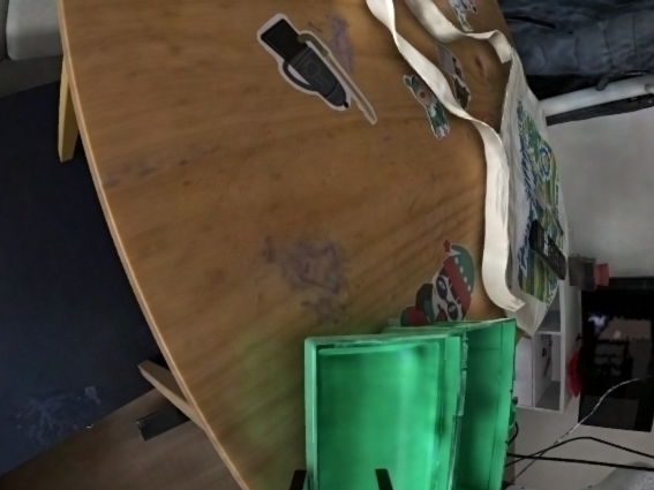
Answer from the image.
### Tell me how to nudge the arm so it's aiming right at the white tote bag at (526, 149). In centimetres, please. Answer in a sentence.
Depth aside, aligning with the white tote bag needs a move of 24.2 cm to the right and 28.3 cm up.

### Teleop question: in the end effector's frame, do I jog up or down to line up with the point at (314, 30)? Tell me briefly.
Move the gripper up.

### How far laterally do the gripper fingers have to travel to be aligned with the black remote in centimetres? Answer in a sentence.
Laterally, the black remote lies away from the gripper tips by 26.5 cm to the right.

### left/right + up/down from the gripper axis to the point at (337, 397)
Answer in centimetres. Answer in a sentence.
It's 0.2 cm to the left and 3.9 cm up in the gripper's frame.

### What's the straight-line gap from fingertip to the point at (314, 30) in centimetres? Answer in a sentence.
Right now, the point at (314, 30) is 25.8 cm from the gripper tips.

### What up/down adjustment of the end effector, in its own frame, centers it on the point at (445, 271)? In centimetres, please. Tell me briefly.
Go 11.3 cm up.

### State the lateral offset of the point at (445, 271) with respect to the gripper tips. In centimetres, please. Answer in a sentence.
The left/right displacement of the point at (445, 271) relative to the tool tip is 8.1 cm to the right.

